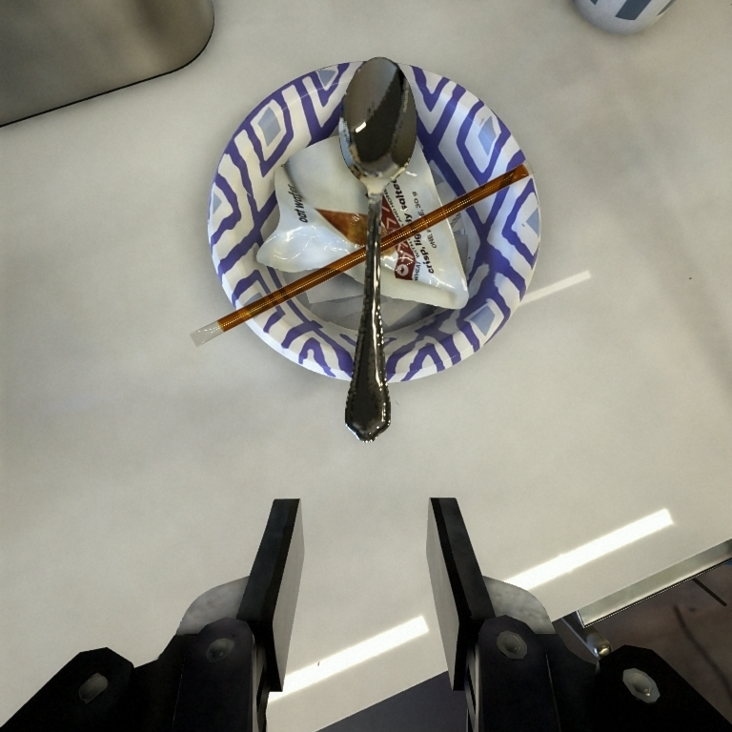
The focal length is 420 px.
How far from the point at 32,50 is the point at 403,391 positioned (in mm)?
235

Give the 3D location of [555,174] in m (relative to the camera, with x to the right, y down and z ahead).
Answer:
(0.105, -0.106, 0.230)

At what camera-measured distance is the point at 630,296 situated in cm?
22.5

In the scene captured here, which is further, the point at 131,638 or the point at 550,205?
the point at 550,205

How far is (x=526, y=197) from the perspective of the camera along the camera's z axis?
19.0cm

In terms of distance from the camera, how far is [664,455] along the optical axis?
0.714 feet

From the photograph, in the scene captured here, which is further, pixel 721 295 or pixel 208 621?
pixel 721 295

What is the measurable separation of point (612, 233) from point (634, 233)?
1.2cm

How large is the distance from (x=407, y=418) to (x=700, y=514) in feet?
0.52

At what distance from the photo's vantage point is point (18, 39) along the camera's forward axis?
18.4cm

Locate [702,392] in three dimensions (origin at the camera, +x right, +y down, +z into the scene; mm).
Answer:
(180, 14, 222)

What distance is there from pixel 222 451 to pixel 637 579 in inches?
8.66

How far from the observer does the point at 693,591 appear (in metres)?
1.06

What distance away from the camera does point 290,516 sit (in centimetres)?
10.6

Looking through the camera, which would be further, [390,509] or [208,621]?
[390,509]

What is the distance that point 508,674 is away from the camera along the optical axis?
0.07 m

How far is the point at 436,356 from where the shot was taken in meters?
0.18
